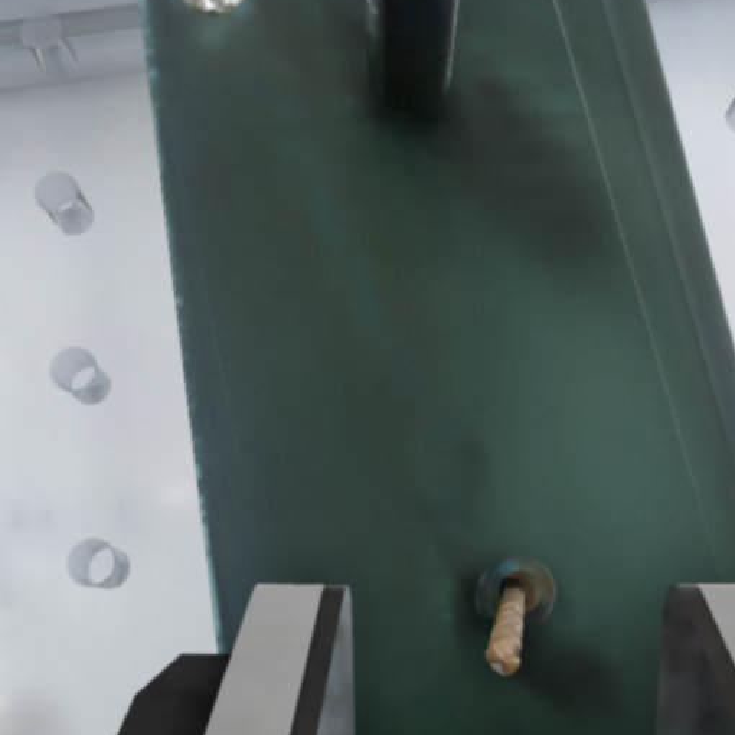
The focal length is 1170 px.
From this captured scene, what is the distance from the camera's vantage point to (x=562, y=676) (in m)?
0.14

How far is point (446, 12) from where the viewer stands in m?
0.14

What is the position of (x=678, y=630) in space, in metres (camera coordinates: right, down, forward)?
(0.022, 0.019, 0.085)

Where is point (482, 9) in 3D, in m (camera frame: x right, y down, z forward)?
(0.016, -0.050, 0.162)

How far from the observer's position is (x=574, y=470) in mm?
146

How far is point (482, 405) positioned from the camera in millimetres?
148

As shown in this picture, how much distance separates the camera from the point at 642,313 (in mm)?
151

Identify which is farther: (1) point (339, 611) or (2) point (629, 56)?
(2) point (629, 56)

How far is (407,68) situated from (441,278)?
0.03 meters

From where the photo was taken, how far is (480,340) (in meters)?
0.15

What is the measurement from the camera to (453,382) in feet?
0.49

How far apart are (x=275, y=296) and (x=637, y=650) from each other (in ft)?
0.21

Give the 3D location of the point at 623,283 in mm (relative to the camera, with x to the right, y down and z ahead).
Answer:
(34, -11, 152)

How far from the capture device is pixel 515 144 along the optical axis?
0.16 m

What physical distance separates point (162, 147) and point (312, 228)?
0.076 feet

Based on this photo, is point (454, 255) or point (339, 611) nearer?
point (339, 611)

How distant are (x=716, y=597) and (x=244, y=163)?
0.310 ft

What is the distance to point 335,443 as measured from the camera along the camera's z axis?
14.8cm

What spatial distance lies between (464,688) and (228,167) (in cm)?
7.3
